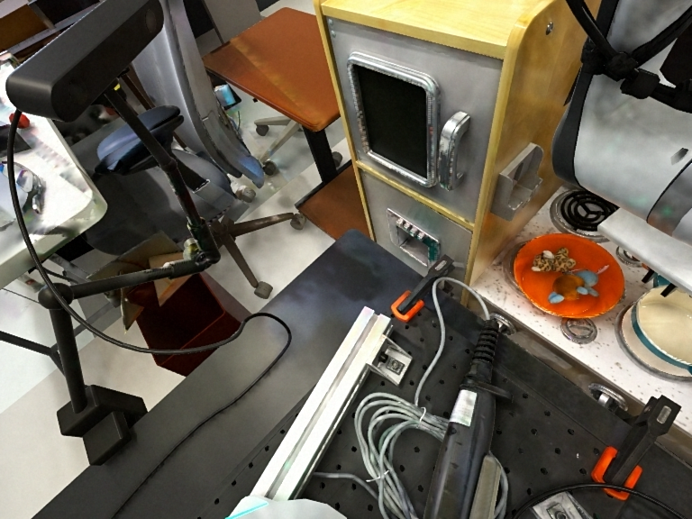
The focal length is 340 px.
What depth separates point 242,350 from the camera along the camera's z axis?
1.622ft

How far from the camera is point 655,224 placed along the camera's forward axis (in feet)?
0.905

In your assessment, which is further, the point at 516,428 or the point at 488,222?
the point at 488,222

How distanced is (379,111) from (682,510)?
549 mm

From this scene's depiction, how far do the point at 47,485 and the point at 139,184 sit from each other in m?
1.106

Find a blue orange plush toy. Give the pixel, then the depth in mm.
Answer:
(570, 286), 551 mm

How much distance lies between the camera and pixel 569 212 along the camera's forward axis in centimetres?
67.3

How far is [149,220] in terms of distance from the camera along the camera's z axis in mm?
1098

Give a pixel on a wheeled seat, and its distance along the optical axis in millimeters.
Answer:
[286,132], 1801 millimeters

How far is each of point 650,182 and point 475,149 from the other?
18.2 cm

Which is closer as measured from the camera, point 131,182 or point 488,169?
point 488,169

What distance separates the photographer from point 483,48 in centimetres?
31.0

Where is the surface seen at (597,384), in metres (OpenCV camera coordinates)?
(0.413, 0.205, 0.554)

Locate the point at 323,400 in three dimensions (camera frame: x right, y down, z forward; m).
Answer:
(-0.026, 0.165, 0.394)

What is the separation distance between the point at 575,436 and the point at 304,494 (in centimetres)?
29.6

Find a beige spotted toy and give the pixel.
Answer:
[559, 265]

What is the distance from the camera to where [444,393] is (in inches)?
15.67

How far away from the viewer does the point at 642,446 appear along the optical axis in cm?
31.2

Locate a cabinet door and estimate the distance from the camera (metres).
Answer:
(405, 104), 0.440 metres

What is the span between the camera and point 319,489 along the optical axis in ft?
1.224

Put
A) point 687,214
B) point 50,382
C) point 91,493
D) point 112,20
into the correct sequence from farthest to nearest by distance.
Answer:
1. point 50,382
2. point 91,493
3. point 112,20
4. point 687,214
